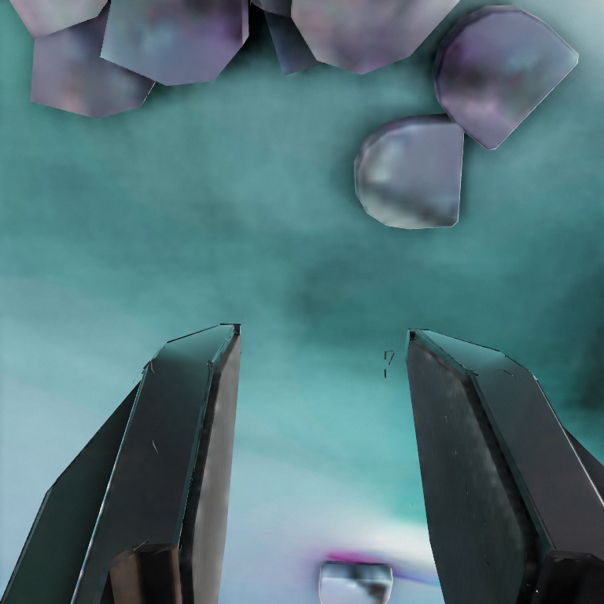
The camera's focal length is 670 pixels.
quick q: pixel column 422, row 211 farther from cam than pixel column 495, row 528? yes
dist pixel column 495, row 528 to pixel column 371, row 344, in inches? About 3 inches.
What distance separates pixel column 385, row 443 from the camera, in inches? 6 inches from the camera.
Which one is more in the foreground, pixel column 395, row 162 or pixel column 371, row 344? Pixel column 395, row 162 is nearer the lens.
Work out how far pixel column 385, row 443 is from pixel column 395, row 162. (Unit: inches) About 3 inches.
how far away is pixel column 408, row 520 from the camera in this shot
(Unit: inches) I'd estimate 6 inches.
Need depth of pixel column 532, row 322 from the camera. (Unit: inches) Roughly 5 inches from the viewpoint.
Measure how far pixel column 422, row 211 and pixel column 408, row 520 are from each other. (Unit: inches) My estimate is 3 inches.
